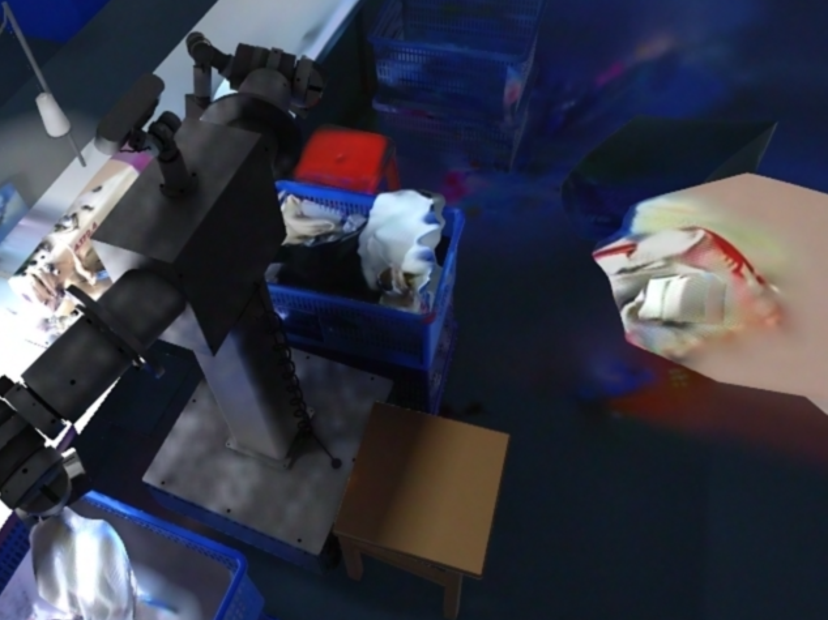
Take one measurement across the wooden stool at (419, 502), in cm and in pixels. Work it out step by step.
True size ≈ 39.0 cm
Edge pixels: (403, 570), (441, 417)
Apparent size = √((441 − 403)² + (570 − 417)²) = 158 px
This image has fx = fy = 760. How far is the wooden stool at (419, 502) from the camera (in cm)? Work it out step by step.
Depth = focal length × true size ÷ apparent size = 760 × 39.0 ÷ 158 = 187.6 cm
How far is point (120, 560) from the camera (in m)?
1.806
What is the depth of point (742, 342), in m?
2.310
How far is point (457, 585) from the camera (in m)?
1.839
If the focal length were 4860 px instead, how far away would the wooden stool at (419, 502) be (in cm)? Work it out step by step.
Depth = focal length × true size ÷ apparent size = 4860 × 39.0 ÷ 158 = 1199.6 cm
